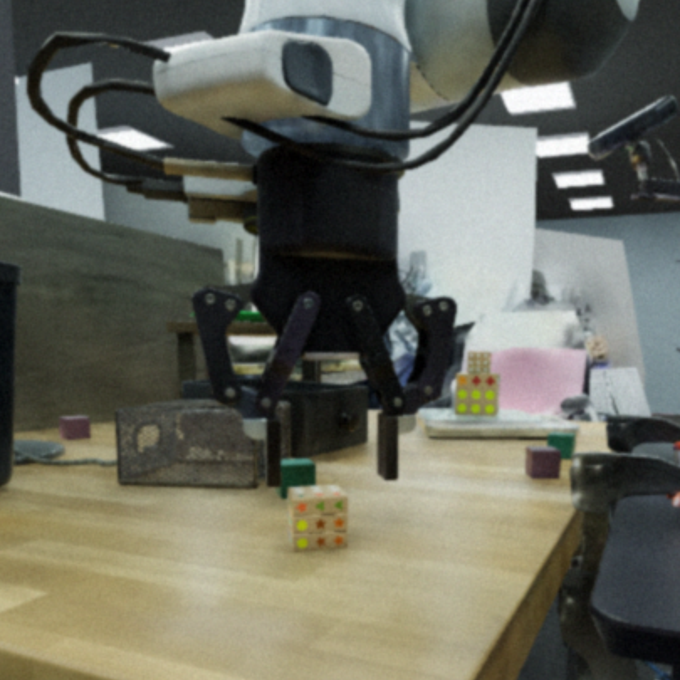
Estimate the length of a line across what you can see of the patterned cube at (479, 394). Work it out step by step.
True size ≈ 5.7 cm
Opposite edges: (455, 394), (498, 394)
Size in pixels = 498 - 455 = 43 px
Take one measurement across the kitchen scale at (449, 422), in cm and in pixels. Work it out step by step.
True size ≈ 20.8 cm
Opposite edges: (418, 423), (575, 423)
Size in pixels = 575 - 418 = 157 px
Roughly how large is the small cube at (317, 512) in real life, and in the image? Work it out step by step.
True size ≈ 3.7 cm
Opposite edges: (316, 485), (319, 550)
Size in pixels = sqrt((319 - 316)^2 + (550 - 485)^2) = 65 px
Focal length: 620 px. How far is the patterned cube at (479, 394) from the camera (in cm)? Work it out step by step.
Distance from the camera = focal length * true size / size in pixels = 620 * 5.7 / 43 = 82.2 cm
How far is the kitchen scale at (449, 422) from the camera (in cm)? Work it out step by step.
Distance from the camera = focal length * true size / size in pixels = 620 * 20.8 / 157 = 82.1 cm
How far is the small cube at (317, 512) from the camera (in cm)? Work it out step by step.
Distance from the camera = focal length * true size / size in pixels = 620 * 3.7 / 65 = 35.3 cm
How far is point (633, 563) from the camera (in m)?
0.327
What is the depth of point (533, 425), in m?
0.784
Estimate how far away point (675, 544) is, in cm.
36.0
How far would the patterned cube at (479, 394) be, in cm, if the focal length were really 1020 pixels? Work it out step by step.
Distance from the camera = focal length * true size / size in pixels = 1020 * 5.7 / 43 = 135.2 cm
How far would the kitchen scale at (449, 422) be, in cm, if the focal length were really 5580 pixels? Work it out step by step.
Distance from the camera = focal length * true size / size in pixels = 5580 * 20.8 / 157 = 739.3 cm
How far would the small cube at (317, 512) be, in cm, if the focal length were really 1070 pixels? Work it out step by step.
Distance from the camera = focal length * true size / size in pixels = 1070 * 3.7 / 65 = 60.9 cm
